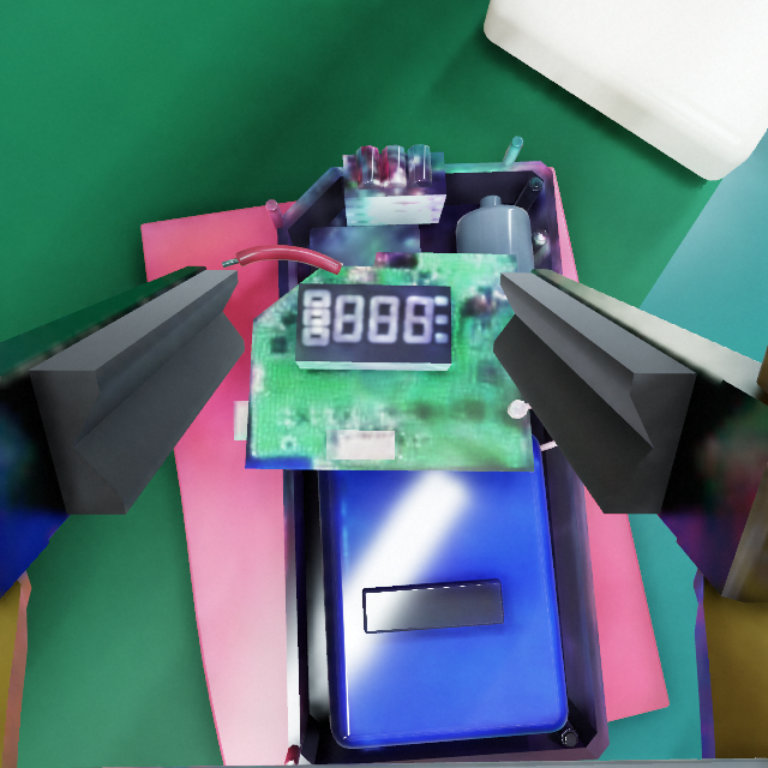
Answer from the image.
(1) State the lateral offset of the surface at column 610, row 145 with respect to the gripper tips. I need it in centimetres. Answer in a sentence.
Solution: For the fingers to line up with the surface at column 610, row 145, the hand should shift 10.6 centimetres right.
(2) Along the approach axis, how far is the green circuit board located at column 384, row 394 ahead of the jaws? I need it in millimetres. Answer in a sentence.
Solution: Along where the gripper points, the separation between its tips and the green circuit board located at column 384, row 394 is 13 millimetres.
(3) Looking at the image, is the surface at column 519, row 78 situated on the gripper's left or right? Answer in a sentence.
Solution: To grasp the surface at column 519, row 78, the jaws have to slide right.
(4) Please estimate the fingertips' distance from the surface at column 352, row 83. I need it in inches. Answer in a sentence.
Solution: Right now, the surface at column 352, row 83 is 5.8 inches from the gripper tips.
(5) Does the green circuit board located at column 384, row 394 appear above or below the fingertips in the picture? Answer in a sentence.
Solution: In the picture, the green circuit board located at column 384, row 394 is below the fingertips.
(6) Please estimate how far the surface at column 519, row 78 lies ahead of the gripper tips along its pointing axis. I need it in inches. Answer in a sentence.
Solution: The approach-axis offset between the TCP and the surface at column 519, row 78 is 5.2 inches.
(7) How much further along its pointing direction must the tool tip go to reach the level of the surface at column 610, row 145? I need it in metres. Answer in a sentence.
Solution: Along the gripper's pointing direction, the surface at column 610, row 145 lies ahead of the fingertips by 0.117 metres.
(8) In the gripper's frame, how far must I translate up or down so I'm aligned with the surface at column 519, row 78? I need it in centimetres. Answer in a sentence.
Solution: The up/down offset of the surface at column 519, row 78 from the tool axis, in the gripper's frame, is 7.1 centimetres up.
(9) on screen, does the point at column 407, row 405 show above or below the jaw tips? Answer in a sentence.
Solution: In the photo, the point at column 407, row 405 is below the jaw tips.
